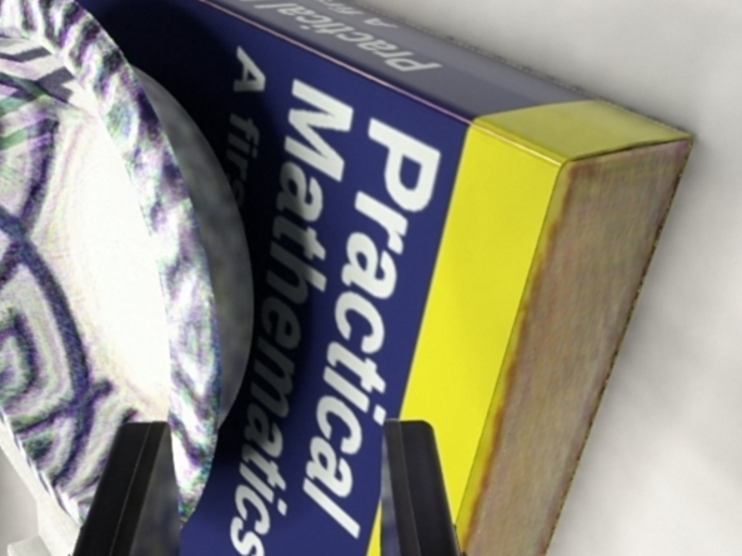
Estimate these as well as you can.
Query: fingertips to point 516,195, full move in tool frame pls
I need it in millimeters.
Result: 42 mm right, 22 mm up, 57 mm forward
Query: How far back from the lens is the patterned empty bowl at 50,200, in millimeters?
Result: about 308 mm
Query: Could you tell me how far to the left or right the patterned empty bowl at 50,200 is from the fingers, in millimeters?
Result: 81 mm left
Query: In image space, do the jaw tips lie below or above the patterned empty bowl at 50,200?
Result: below
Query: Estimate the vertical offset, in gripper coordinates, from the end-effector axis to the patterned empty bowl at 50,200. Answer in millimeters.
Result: 21 mm down
